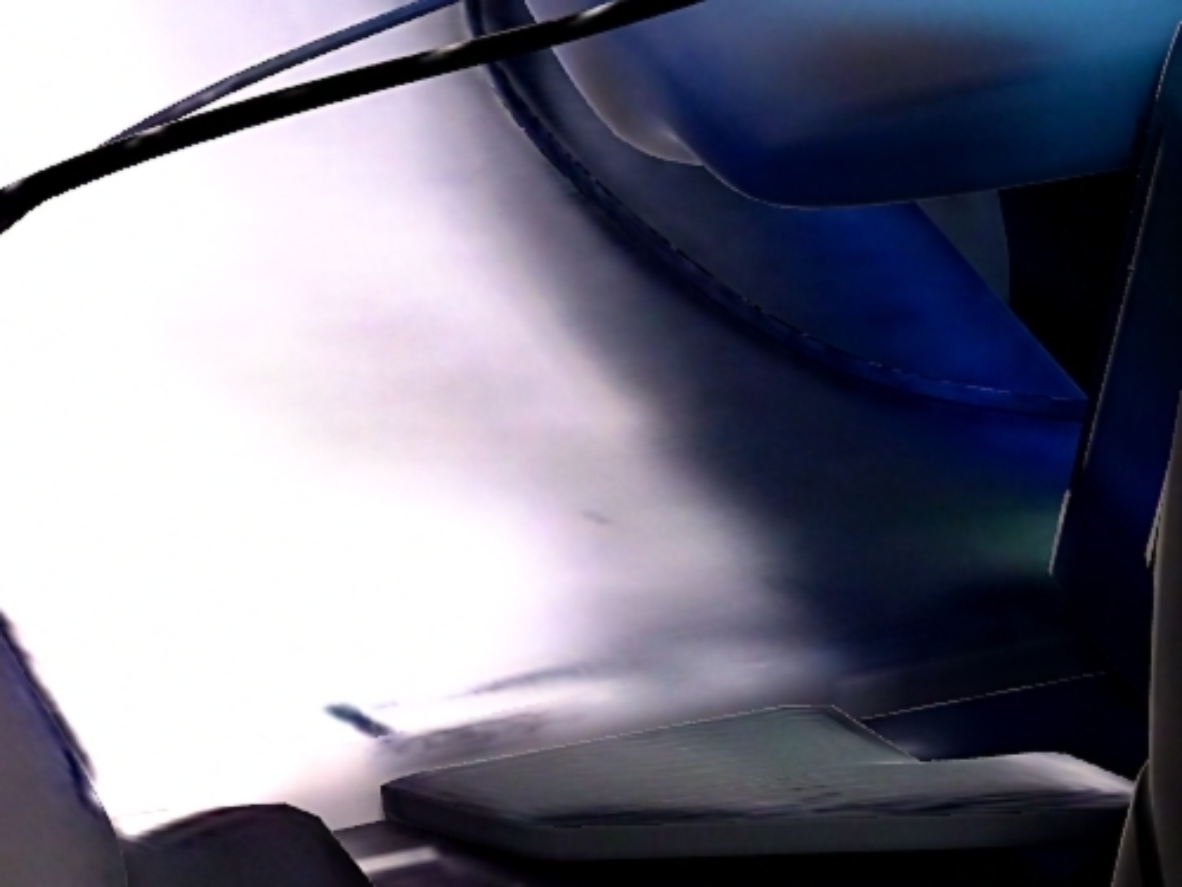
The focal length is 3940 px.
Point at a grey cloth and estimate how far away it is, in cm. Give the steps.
Position in the image: (734, 762)
Opposite edges: (380, 793), (1103, 770)
Span in the image = √((1103 - 380)² + (793 - 770)²) = 723 px
Real span ≈ 20.9 cm
Depth = focal length · real span / span in the image = 3940 · 20.9 / 723 = 113.9 cm
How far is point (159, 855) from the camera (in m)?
1.103
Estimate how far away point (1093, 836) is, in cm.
113.6
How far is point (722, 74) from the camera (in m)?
1.133
